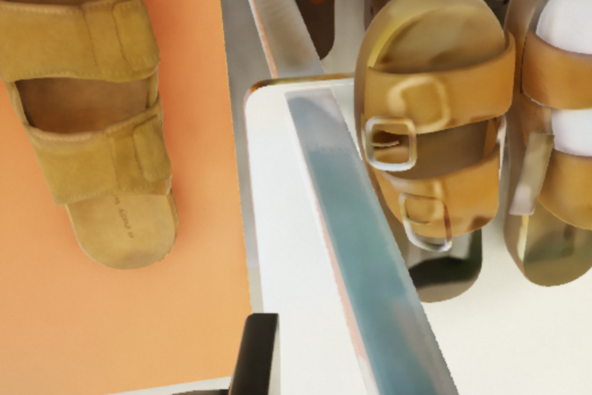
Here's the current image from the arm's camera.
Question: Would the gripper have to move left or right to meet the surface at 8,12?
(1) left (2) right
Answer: (1) left

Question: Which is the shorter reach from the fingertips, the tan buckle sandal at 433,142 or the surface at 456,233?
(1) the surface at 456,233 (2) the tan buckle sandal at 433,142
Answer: (1) the surface at 456,233

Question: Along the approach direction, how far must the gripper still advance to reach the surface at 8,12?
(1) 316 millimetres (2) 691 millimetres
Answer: (1) 316 millimetres

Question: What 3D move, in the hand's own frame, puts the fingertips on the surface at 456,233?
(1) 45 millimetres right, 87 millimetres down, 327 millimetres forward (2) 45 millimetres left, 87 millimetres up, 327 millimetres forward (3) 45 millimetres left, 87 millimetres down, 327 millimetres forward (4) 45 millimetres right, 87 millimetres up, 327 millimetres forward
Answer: (1) 45 millimetres right, 87 millimetres down, 327 millimetres forward

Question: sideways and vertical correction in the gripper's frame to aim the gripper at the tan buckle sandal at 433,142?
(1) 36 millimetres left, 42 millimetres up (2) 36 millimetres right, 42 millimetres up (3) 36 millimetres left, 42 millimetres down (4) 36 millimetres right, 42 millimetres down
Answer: (4) 36 millimetres right, 42 millimetres down

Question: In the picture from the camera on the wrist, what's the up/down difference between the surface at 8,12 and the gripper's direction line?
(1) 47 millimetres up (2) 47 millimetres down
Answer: (1) 47 millimetres up

